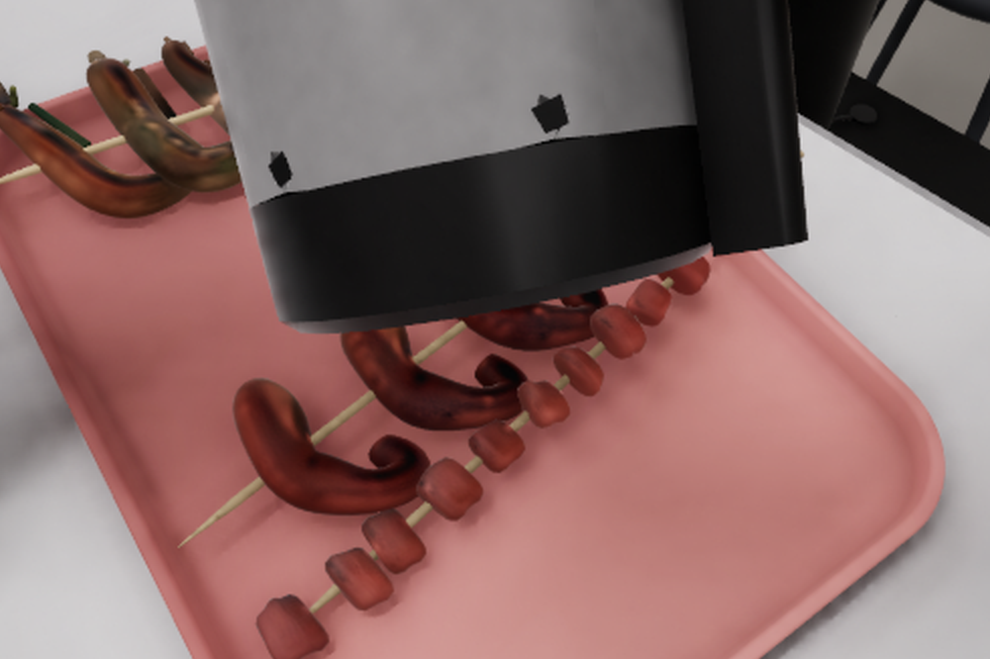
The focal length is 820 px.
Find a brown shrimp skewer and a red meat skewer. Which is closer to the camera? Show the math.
Brown shrimp skewer: at (65, 146), depth ≈ 28.8 cm
Red meat skewer: at (364, 587), depth ≈ 21.7 cm
Depths: 21.7 < 28.8
Closer to the camera: red meat skewer
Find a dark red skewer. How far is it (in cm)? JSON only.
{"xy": [386, 377], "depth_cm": 24.2}
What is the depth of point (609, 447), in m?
0.253
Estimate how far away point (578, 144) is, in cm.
9.1
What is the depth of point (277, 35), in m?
0.089
